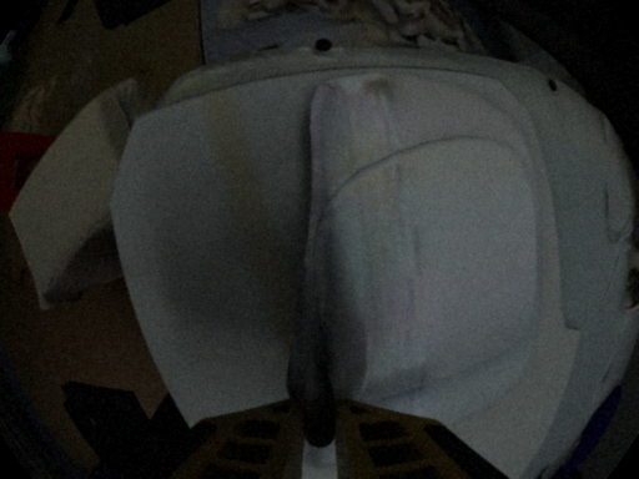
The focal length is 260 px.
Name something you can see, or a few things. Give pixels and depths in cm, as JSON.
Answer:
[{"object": "folded white cloth", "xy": [447, 176], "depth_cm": 10.0}]

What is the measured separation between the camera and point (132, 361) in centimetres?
82.4

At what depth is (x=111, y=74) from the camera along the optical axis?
659 millimetres

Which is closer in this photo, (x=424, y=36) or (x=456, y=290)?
(x=456, y=290)

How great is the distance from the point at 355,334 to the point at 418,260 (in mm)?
41

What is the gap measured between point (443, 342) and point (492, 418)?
12.2cm

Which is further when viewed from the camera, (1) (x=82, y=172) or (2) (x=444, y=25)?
(2) (x=444, y=25)

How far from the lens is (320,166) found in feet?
0.29

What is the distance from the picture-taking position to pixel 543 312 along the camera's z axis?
0.419 feet

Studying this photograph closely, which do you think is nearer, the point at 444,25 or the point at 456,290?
the point at 456,290

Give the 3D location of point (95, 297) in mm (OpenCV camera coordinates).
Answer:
(-944, 245, 776)

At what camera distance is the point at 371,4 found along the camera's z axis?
0.64 m

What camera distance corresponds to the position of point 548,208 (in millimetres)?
119

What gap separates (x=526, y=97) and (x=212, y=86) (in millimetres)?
193

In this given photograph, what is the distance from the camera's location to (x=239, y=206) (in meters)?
0.10

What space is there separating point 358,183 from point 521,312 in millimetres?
121

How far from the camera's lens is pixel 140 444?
10.5 cm

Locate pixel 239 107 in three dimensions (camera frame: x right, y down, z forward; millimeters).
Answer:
(-35, -58, 99)
